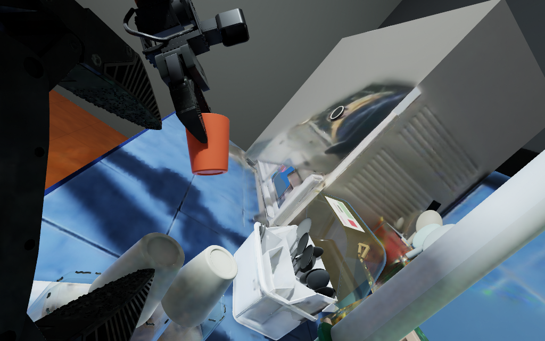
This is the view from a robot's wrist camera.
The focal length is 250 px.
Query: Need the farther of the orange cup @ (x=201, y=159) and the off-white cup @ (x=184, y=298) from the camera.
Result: the orange cup
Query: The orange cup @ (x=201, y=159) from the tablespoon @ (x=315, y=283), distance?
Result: around 297 mm
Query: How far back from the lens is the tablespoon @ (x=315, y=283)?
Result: around 442 mm
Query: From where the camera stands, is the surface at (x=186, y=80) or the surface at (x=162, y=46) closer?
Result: the surface at (x=186, y=80)
